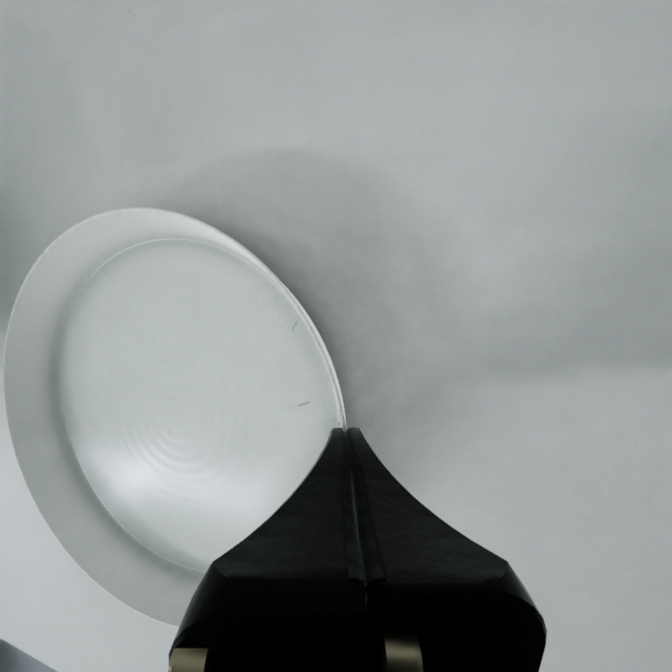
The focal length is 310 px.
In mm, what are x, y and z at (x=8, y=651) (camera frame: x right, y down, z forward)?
(-381, 366, 359)

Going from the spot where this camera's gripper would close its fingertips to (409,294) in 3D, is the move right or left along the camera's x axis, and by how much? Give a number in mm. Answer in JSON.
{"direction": "right", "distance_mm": 28}

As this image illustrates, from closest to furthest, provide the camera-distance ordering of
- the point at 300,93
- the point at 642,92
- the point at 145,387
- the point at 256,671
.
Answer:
1. the point at 256,671
2. the point at 642,92
3. the point at 300,93
4. the point at 145,387

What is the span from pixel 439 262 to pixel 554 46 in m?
0.079

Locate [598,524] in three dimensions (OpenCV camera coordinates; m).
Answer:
(0.103, 0.074, 0.122)

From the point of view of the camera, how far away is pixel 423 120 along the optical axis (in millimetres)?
121

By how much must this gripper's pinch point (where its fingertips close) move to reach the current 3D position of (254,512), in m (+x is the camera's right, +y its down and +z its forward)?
(-0.042, 0.038, 0.033)

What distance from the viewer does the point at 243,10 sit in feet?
0.451

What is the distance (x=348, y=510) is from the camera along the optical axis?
0.206ft

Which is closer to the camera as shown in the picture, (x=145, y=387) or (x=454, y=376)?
(x=454, y=376)

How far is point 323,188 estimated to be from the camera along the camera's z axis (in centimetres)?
13.7

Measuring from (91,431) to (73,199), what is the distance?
137mm

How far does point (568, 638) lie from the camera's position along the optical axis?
13.1cm

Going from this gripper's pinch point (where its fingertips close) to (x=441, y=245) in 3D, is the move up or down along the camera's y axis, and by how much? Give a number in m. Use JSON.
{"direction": "up", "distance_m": 0.080}

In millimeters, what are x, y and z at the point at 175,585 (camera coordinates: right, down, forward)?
(-81, 126, 155)

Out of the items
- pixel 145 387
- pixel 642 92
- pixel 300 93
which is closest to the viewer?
pixel 642 92

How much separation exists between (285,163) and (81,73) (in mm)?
137

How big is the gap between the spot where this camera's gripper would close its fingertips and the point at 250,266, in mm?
85

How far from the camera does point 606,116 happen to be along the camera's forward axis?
104 mm

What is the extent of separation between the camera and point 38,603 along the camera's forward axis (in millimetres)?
257

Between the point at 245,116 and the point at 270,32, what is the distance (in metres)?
0.035

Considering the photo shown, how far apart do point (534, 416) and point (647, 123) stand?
0.349ft

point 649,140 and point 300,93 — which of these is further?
point 300,93

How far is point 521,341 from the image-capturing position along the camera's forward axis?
121mm

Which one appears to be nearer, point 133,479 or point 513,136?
point 513,136

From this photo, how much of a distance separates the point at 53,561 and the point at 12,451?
9.1 centimetres

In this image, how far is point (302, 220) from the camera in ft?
0.467
